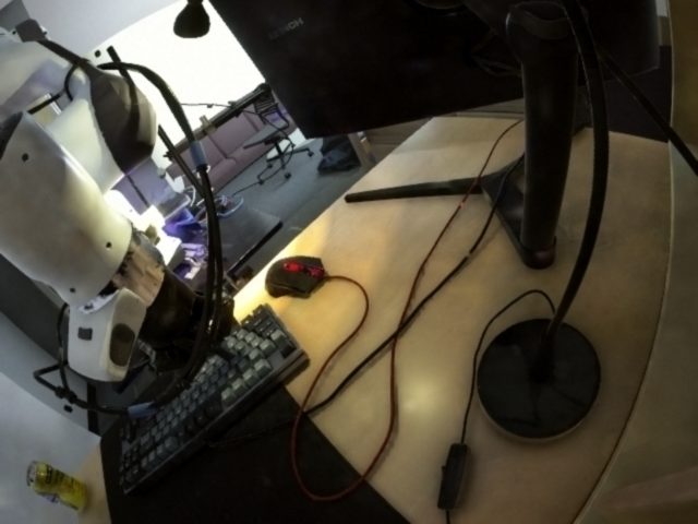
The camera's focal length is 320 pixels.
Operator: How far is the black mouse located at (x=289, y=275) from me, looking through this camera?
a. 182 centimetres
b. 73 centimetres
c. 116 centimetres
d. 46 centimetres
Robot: d
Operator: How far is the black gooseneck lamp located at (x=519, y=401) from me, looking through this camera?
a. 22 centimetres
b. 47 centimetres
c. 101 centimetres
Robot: a
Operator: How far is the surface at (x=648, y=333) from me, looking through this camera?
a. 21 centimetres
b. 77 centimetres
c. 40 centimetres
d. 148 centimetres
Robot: a
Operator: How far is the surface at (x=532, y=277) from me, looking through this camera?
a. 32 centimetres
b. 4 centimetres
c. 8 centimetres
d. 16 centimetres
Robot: a
